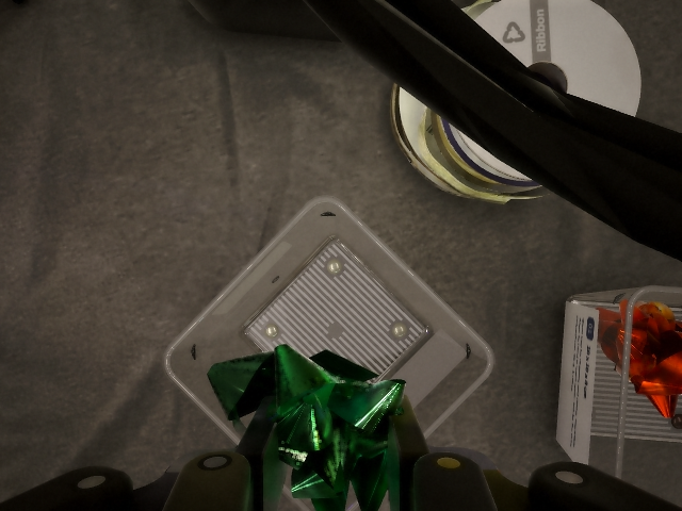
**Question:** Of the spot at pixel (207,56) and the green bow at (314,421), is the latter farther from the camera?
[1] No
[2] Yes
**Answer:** 1

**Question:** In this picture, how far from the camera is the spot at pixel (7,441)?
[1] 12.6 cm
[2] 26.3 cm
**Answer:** 2

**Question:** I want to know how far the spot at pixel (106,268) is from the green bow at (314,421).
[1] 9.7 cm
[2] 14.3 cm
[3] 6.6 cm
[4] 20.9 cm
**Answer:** 4

